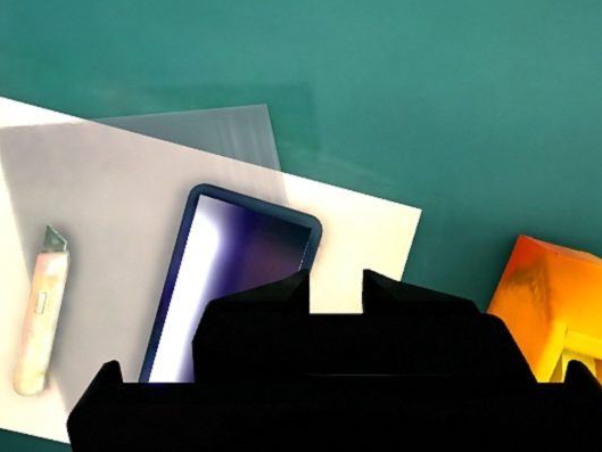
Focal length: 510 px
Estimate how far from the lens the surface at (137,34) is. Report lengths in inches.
The camera is 11.7 inches from the surface at (137,34).
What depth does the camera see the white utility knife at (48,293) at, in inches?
It's roughly 12.2 inches from the lens.
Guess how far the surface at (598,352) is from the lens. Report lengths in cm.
I'd estimate 23.9 centimetres.
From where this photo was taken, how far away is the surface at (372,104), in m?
The camera is 0.300 metres from the surface at (372,104).
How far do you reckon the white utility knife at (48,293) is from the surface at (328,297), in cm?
About 16.9 centimetres apart.
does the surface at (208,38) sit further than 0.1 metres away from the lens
Yep
